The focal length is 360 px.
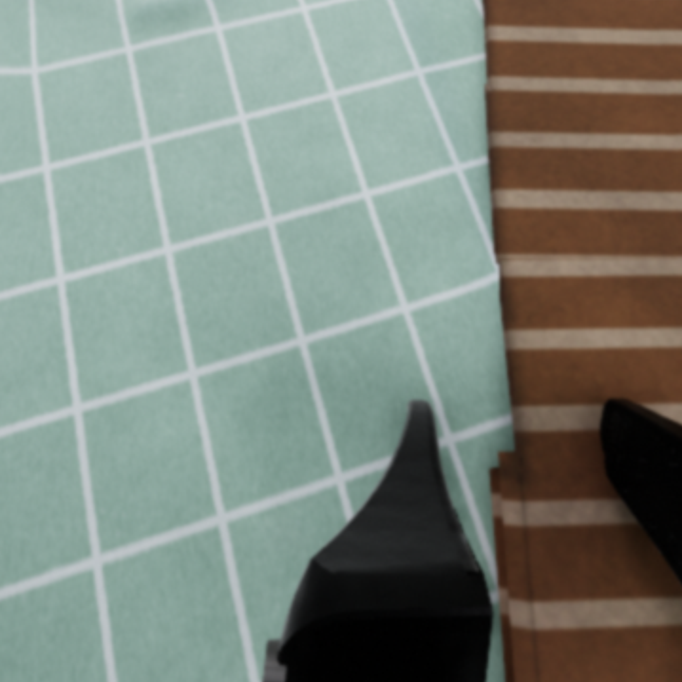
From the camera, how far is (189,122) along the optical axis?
15.0 cm

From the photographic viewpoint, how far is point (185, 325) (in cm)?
14.1

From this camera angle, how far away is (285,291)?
13.7cm

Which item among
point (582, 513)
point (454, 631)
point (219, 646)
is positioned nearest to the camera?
point (454, 631)

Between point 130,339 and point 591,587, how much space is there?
0.17 m

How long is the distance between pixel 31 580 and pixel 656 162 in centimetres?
25.8

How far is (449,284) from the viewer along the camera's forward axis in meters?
0.13

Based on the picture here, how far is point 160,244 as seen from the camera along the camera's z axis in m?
0.15

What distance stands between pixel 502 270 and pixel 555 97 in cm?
7.9

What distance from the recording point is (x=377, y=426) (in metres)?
0.13

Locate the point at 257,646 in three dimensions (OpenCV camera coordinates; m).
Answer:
(-0.023, 0.089, 0.128)

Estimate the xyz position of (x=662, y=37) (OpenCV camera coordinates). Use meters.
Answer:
(0.138, -0.131, 0.121)

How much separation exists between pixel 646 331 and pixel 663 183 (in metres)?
0.06

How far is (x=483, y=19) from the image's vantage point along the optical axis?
5.42 inches

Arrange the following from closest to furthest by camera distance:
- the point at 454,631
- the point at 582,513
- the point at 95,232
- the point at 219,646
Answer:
the point at 454,631 < the point at 582,513 < the point at 219,646 < the point at 95,232

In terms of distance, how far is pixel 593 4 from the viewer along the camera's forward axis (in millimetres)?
127

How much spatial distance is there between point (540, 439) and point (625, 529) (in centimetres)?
3.5

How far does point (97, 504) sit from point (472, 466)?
12.1cm

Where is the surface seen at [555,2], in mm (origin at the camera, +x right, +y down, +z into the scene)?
(94, -150, 129)

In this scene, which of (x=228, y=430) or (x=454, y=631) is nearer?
(x=454, y=631)

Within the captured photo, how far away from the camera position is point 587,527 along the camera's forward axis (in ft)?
0.35

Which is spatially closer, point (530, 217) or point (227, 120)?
point (530, 217)

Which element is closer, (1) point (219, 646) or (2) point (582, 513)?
(2) point (582, 513)
